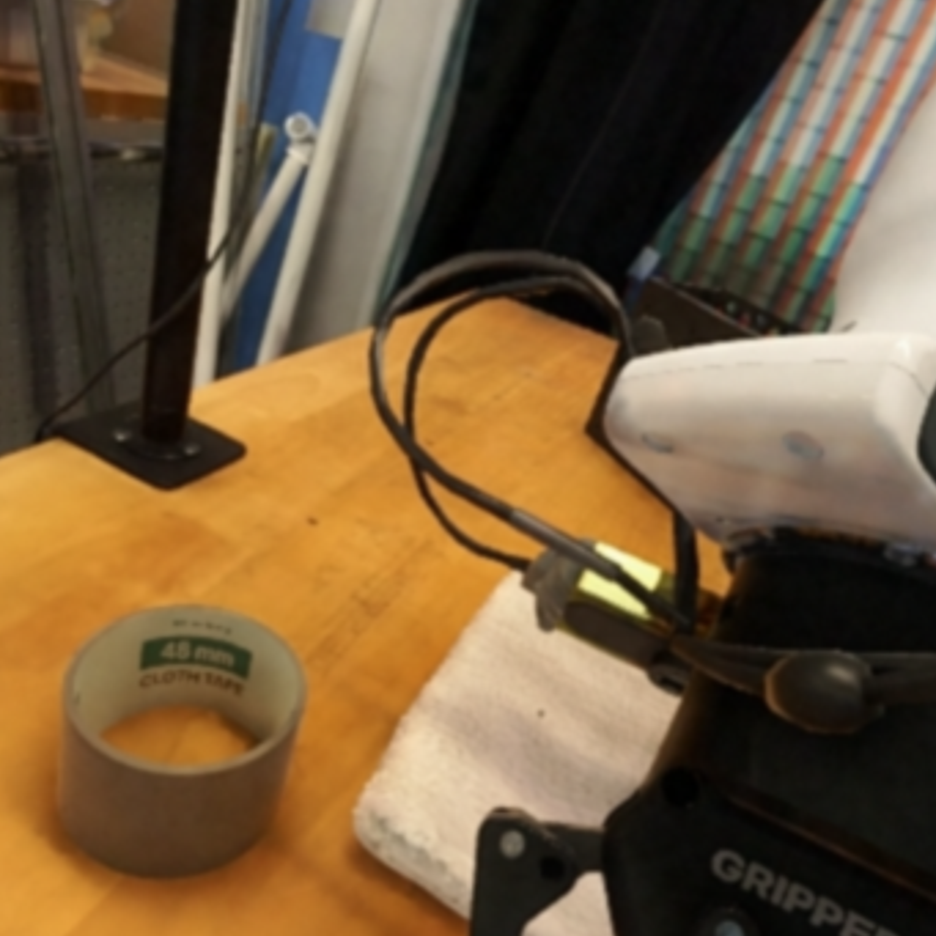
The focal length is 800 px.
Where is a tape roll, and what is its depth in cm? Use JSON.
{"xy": [133, 805], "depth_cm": 23.8}
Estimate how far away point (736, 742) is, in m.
0.17
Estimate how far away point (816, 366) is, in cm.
13.6
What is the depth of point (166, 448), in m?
0.46
